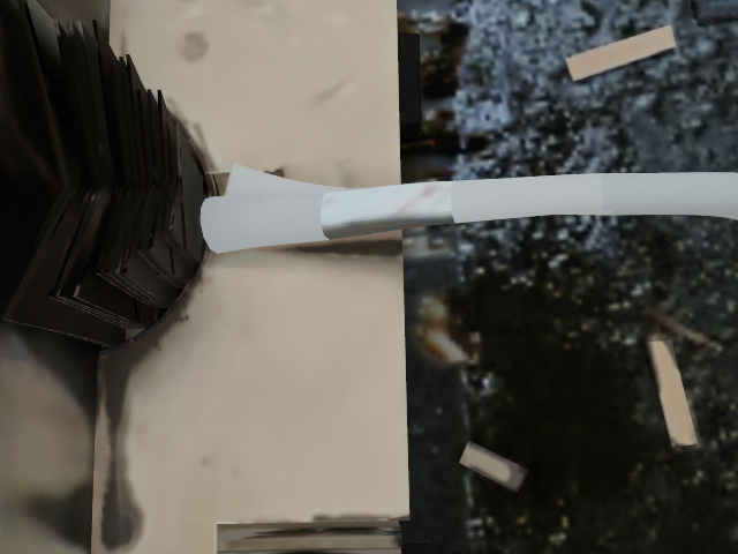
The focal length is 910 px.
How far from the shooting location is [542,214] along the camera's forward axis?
0.246 meters

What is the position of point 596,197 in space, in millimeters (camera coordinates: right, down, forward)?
(60, -21, 239)

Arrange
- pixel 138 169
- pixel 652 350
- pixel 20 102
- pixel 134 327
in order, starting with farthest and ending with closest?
pixel 652 350 → pixel 134 327 → pixel 138 169 → pixel 20 102

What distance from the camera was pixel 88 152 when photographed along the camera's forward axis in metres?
0.248

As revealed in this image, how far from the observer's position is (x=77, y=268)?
227mm

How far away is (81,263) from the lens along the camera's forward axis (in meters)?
0.230

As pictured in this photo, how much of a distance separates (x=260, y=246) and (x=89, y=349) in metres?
0.060

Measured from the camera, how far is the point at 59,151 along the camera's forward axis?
0.247 m

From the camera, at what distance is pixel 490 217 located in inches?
9.84

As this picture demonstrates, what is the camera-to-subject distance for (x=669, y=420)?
0.644m

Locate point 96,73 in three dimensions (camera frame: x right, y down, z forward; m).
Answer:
(-0.072, -0.054, 0.240)

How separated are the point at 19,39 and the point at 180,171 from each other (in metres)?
0.052

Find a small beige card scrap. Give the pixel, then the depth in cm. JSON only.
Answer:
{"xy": [617, 57], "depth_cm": 68.8}

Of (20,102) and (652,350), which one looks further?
(652,350)

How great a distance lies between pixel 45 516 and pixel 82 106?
0.351 ft

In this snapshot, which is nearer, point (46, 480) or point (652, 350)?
point (46, 480)

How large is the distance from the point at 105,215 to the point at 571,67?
0.516m

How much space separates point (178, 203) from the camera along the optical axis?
254mm
